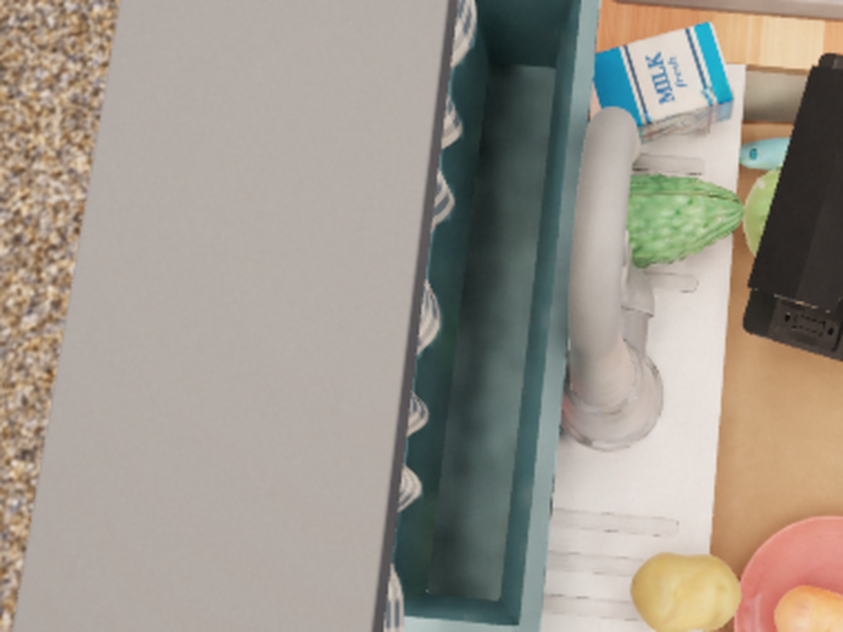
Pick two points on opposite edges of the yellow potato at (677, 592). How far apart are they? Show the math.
Actual size ≈ 4.6 cm
Edge pixels: (630, 592), (740, 592)
Apparent size = 740 - 630 = 110 px
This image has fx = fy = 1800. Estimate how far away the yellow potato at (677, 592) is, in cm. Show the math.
Depth = focal length · actual size / apparent size = 1800 · 4.6 / 110 = 75.3 cm
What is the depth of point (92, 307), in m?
0.287
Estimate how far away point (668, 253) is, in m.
0.792
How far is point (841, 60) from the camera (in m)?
0.762
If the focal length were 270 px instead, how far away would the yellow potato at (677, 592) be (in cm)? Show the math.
Depth = focal length · actual size / apparent size = 270 · 4.6 / 110 = 11.3 cm
